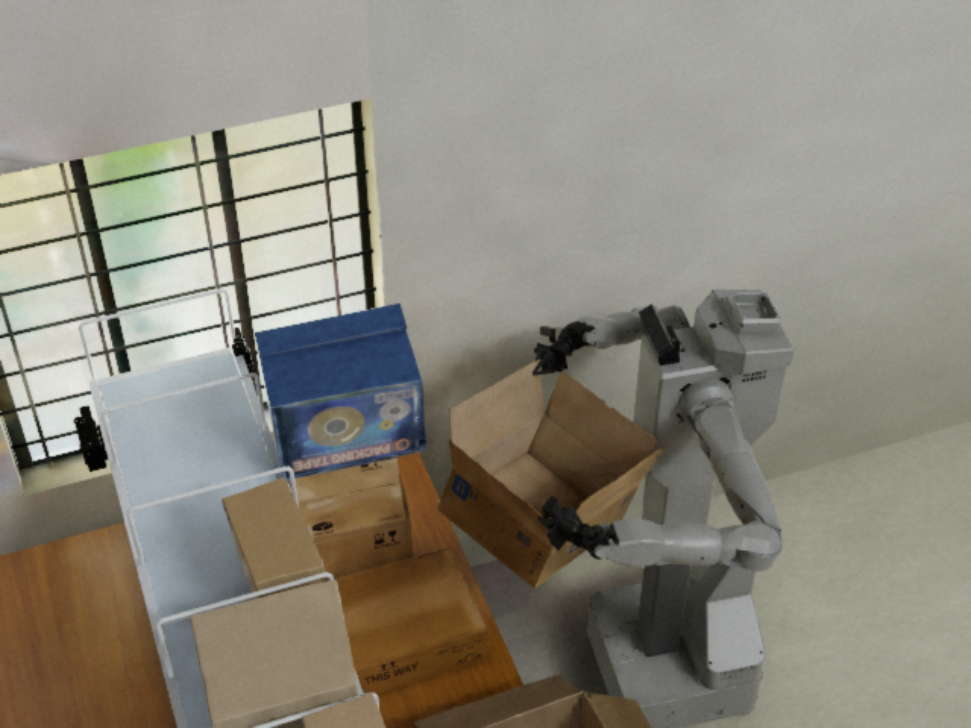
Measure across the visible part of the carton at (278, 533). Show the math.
True span ≈ 17.5 cm
Edge pixels: (236, 547), (306, 524)
Span in the image = √((306 − 236)² + (547 − 524)²) = 74 px
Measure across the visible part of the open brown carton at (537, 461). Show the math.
True span ≈ 56.2 cm
Edge pixels: (475, 540), (593, 392)
Span in the image = √((593 − 475)² + (540 − 392)²) = 189 px
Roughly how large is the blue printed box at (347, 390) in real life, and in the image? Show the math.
True span ≈ 40.2 cm
Edge pixels: (268, 406), (419, 376)
Span in the image = √((419 − 268)² + (406 − 376)²) = 154 px
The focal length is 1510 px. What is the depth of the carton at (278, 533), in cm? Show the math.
Depth = focal length × true span / span in the image = 1510 × 17.5 / 74 = 357.1 cm
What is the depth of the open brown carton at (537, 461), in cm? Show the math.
Depth = focal length × true span / span in the image = 1510 × 56.2 / 189 = 449.0 cm
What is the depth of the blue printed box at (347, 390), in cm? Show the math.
Depth = focal length × true span / span in the image = 1510 × 40.2 / 154 = 394.2 cm
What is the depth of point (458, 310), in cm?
486.2
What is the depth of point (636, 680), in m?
5.165
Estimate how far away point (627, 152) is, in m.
4.660
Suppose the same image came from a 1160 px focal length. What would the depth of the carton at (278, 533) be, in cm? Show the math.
Depth = focal length × true span / span in the image = 1160 × 17.5 / 74 = 274.3 cm
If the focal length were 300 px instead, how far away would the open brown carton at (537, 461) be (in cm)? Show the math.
Depth = focal length × true span / span in the image = 300 × 56.2 / 189 = 89.2 cm
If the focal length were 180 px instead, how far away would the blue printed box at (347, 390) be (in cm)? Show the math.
Depth = focal length × true span / span in the image = 180 × 40.2 / 154 = 47.0 cm
